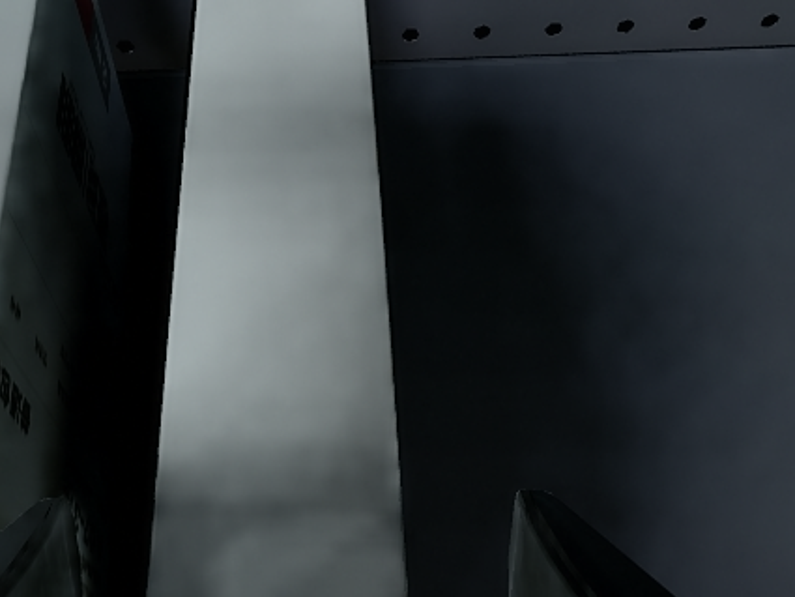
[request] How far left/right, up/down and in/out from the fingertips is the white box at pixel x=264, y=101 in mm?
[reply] left by 4, up by 31, forward by 68
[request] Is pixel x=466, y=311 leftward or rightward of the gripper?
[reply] right
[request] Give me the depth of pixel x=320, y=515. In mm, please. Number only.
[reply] 106
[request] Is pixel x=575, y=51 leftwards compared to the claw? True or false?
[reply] False.
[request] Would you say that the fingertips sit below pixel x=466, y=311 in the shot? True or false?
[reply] True.
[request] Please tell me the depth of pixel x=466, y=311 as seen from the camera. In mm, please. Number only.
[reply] 232
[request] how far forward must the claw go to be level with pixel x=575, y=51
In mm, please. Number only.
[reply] 235
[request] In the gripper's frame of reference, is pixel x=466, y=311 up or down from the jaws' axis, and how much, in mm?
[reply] down by 46
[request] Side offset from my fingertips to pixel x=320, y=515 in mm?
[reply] right by 4
